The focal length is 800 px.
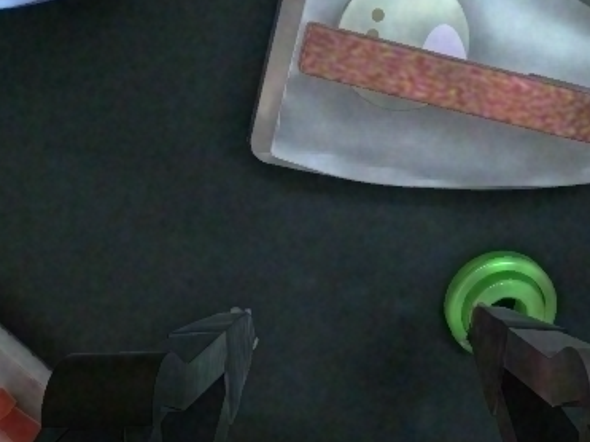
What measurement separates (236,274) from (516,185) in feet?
0.296

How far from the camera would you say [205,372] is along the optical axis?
0.558 ft

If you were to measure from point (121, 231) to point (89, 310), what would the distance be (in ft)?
0.094

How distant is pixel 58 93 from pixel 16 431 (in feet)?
0.333

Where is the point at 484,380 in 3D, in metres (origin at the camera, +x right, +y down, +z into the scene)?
(0.047, 0.040, 0.195)

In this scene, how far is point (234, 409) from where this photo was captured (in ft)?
0.632

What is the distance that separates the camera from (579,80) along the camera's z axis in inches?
8.27

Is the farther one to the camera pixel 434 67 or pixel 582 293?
pixel 582 293

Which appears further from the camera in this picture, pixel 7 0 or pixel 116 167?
pixel 116 167

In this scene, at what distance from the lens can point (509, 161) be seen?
216mm

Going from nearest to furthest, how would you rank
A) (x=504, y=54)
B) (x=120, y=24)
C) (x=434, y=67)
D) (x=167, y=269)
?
(x=434, y=67)
(x=504, y=54)
(x=120, y=24)
(x=167, y=269)

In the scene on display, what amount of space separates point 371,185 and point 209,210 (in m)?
0.050

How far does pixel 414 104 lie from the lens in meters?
0.203

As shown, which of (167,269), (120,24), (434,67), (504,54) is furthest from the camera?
(167,269)

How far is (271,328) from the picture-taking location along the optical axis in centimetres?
25.7

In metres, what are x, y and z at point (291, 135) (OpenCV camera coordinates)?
(-0.001, -0.023, 0.214)

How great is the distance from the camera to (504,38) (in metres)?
0.207

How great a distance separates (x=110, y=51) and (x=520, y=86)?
123 mm

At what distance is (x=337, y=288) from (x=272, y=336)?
0.026 meters

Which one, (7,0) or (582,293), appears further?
(582,293)

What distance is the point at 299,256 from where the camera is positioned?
25.0 centimetres

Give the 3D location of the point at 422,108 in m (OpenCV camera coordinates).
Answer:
(0.034, -0.030, 0.212)

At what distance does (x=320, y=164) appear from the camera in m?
0.216
